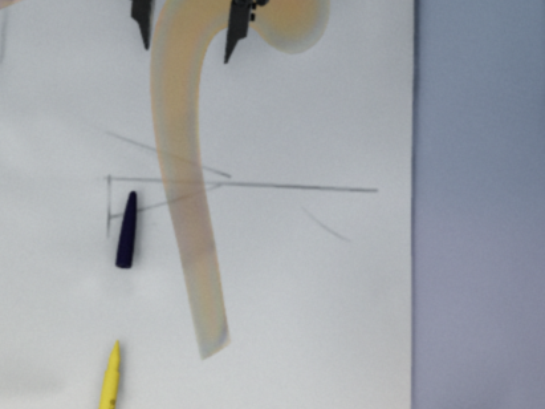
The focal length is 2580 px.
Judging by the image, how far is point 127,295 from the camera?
5.617ft

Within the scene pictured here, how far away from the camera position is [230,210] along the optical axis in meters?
1.728

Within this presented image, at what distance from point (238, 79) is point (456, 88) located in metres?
0.149

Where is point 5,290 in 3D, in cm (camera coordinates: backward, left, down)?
(-171.2, 17.7, 5.7)

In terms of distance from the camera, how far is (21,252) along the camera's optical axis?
5.639 ft

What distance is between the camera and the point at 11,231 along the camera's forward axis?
1722 millimetres

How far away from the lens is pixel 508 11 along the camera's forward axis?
5.805ft

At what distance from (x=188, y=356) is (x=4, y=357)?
121 millimetres

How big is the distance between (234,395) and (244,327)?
0.150 feet

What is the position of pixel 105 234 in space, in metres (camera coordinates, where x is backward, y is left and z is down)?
(-1.723, 0.111, 0.020)

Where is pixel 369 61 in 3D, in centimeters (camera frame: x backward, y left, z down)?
(-175.6, -6.6, -9.7)

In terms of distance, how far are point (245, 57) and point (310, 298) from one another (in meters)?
0.173

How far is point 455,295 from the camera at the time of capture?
1717mm

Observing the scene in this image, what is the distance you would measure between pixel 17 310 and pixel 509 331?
32.6 centimetres

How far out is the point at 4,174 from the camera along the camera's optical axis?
1.733 m

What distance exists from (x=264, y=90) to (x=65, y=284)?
18.9 centimetres

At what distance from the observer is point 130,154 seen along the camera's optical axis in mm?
1737

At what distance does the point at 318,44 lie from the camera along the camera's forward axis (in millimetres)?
1760
